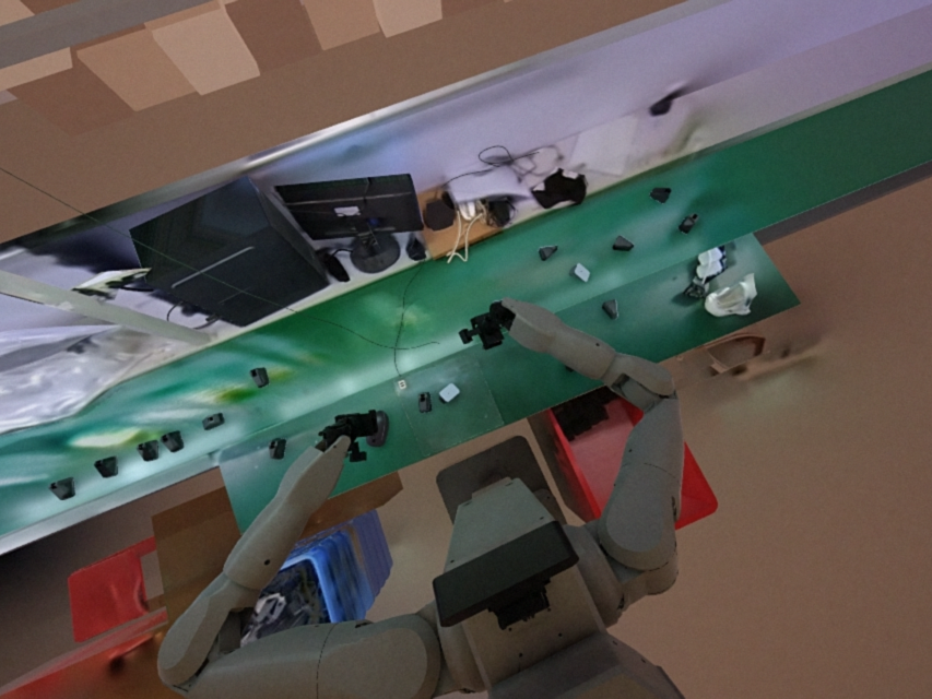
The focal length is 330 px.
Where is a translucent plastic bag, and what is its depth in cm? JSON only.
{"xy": [46, 369], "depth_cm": 117.4}
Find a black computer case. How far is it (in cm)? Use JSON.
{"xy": [272, 264], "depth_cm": 104.2}
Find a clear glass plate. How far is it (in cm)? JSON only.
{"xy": [441, 427], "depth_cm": 116.1}
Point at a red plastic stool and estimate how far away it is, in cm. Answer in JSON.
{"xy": [118, 597], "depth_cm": 136.7}
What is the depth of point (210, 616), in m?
0.62
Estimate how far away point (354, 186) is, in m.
1.02
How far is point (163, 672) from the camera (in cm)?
58.2
